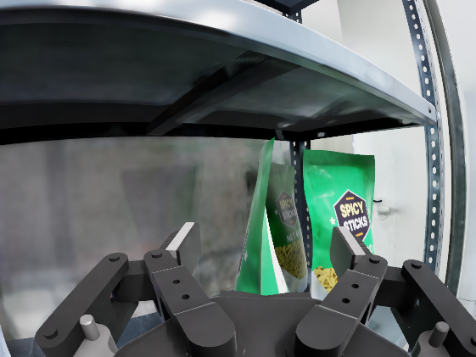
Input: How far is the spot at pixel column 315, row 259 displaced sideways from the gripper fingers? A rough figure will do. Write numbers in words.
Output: seven centimetres to the right
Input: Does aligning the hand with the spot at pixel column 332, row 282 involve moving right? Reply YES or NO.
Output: YES
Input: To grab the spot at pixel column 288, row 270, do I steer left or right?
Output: right
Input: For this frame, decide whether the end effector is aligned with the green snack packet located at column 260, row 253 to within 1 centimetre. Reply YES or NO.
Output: NO
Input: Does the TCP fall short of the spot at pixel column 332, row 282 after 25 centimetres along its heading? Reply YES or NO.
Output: NO
